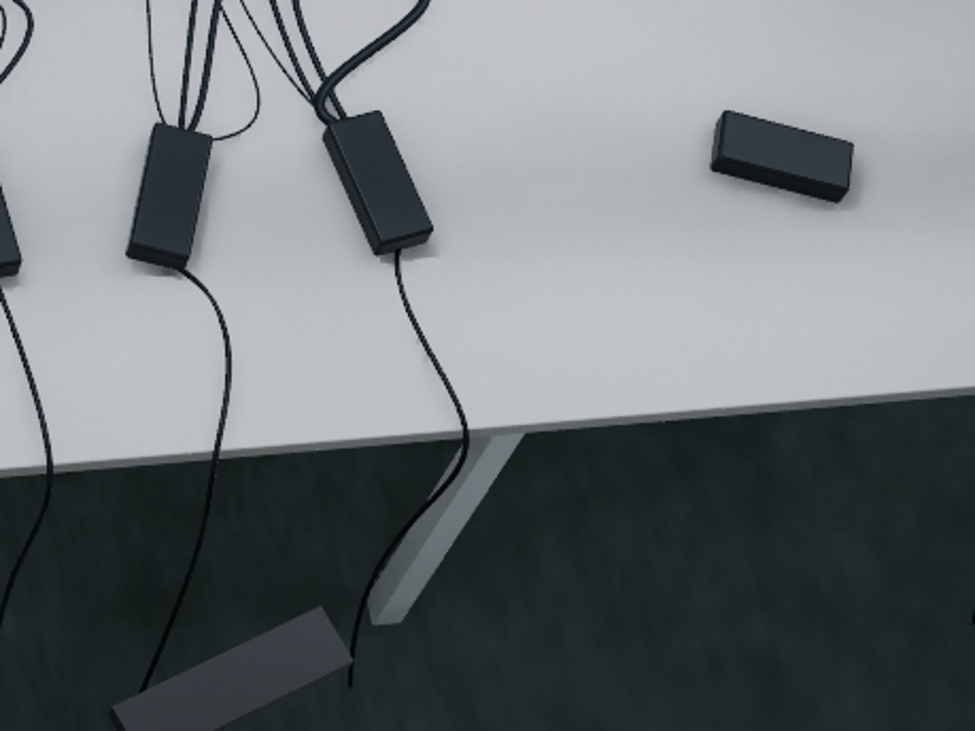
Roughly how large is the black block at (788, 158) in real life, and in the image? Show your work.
True size ≈ 16.3 cm
Opposite edges: (714, 139), (849, 174)
Apparent size = √((849 - 714)² + (174 - 139)²) = 139 px
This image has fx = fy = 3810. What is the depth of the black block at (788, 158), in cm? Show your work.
Distance from the camera = focal length · true size / apparent size = 3810 · 16.3 / 139 = 446.8 cm
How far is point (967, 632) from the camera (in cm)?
504.2
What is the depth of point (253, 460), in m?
4.904
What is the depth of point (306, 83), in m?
4.307
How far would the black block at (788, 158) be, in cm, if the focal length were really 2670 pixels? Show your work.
Distance from the camera = focal length · true size / apparent size = 2670 · 16.3 / 139 = 313.1 cm
